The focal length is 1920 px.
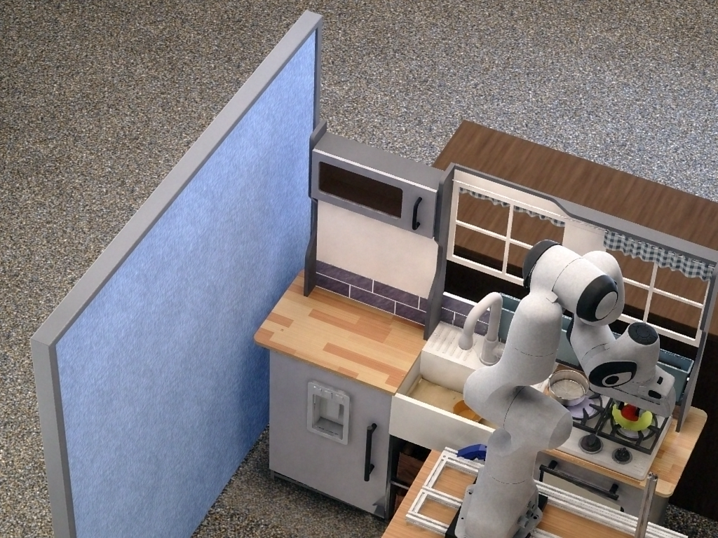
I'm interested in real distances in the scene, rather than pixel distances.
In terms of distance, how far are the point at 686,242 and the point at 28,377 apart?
2000 mm

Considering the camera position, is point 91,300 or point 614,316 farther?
point 614,316

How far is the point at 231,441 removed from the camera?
5.00 meters

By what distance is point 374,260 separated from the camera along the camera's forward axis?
4.76 metres

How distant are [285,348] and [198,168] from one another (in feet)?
2.43

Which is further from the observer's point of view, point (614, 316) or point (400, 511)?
point (400, 511)

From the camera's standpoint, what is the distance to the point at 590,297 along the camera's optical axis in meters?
3.94

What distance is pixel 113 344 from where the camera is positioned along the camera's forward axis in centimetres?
407.2

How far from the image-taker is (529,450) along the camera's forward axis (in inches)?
163.61

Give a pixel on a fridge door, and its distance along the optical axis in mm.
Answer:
(313, 447), 4962 mm

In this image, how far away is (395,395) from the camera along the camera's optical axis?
4.68 meters

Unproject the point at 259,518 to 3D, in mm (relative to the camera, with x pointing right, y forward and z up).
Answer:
(-261, 5048, -655)

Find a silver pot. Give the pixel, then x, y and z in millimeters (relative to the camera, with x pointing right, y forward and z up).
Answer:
(576, 383), at (528, 4669, -279)

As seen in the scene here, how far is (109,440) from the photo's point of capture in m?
4.23

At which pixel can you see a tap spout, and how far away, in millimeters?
[468,345], 4578 millimeters

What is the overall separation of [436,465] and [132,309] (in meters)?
0.85

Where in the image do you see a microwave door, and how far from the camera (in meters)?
(337,181), 4.584 meters

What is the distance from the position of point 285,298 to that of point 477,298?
49.7cm

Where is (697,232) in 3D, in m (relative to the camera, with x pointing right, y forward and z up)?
(0.864, 4.902, 0.094)

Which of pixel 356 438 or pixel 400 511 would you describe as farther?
pixel 356 438

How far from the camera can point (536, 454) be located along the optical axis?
421.8 cm
